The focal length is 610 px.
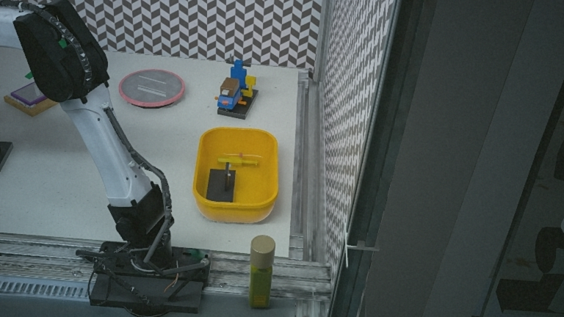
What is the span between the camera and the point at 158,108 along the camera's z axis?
4.843 ft

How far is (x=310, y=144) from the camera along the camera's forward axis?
1.481m

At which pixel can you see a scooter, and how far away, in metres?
[228,88], 1.420 metres

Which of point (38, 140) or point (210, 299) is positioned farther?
point (38, 140)

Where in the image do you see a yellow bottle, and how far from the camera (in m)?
[259, 279], 0.987 m

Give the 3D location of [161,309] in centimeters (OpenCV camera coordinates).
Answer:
(-19.8, 24.9, 100.7)

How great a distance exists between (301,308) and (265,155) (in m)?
0.406

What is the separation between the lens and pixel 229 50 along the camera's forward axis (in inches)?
66.77

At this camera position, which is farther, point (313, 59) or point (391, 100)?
point (313, 59)

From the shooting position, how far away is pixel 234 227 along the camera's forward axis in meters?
1.186

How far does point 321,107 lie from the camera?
1614mm

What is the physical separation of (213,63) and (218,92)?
147 millimetres

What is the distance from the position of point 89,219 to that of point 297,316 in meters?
0.447

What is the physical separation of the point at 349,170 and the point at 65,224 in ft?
1.844

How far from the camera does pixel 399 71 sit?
532 millimetres

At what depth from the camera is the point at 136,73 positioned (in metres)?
1.549

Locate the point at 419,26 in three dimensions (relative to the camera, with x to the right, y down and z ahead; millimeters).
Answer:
(112, -108, 496)

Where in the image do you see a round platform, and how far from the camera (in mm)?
(155, 93), 1483 mm

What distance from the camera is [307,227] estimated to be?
1.258 meters

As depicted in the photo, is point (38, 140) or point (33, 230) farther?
point (38, 140)
